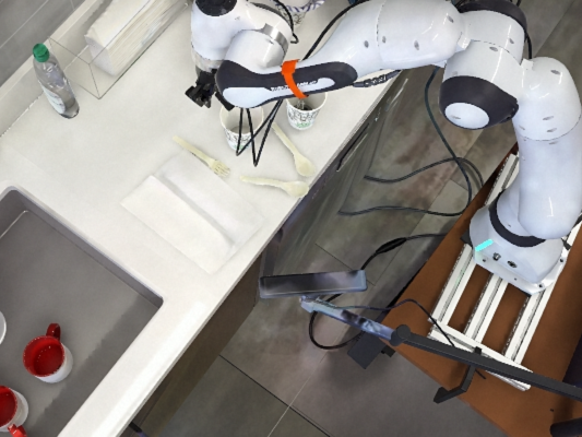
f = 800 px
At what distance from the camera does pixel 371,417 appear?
Seen from the camera, pixel 371,417 lies at a depth of 2.4 m.
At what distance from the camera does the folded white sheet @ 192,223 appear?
Seen from the camera, the folded white sheet @ 192,223 lies at a depth of 1.6 m.
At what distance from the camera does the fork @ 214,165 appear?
Seen from the camera, the fork @ 214,165 lies at a depth of 1.7 m.
